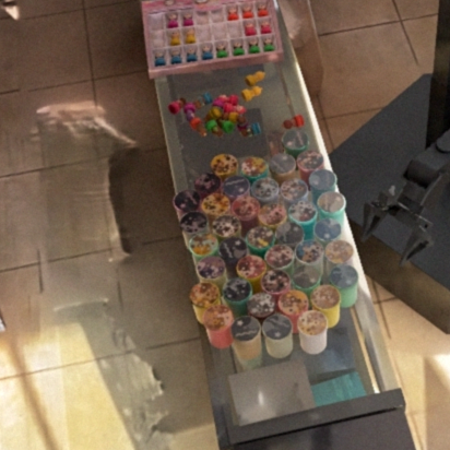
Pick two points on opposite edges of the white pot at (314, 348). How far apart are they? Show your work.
Actual size ~ 4.3 cm
Edges: (300, 344), (326, 342)
Size in pixels = sqrt((326 - 300)**2 + (344 - 342)**2) = 26 px
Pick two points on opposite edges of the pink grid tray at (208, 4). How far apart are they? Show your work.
Actual size ~ 27.7 cm
Edges: (144, 40), (277, 22)
Size in pixels = sqrt((277 - 144)**2 + (40 - 22)**2) = 134 px
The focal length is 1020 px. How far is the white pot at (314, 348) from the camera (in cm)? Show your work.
Depth = focal length * actual size / size in pixels = 1020 * 4.3 / 26 = 168.7 cm
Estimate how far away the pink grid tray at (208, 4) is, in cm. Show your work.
Depth = focal length * actual size / size in pixels = 1020 * 27.7 / 134 = 210.9 cm
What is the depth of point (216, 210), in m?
1.789
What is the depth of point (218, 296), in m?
1.687
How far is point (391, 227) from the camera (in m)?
2.689
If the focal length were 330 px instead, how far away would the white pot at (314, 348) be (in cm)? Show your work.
Depth = focal length * actual size / size in pixels = 330 * 4.3 / 26 = 54.6 cm
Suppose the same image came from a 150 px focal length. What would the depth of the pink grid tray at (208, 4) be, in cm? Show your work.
Depth = focal length * actual size / size in pixels = 150 * 27.7 / 134 = 31.0 cm
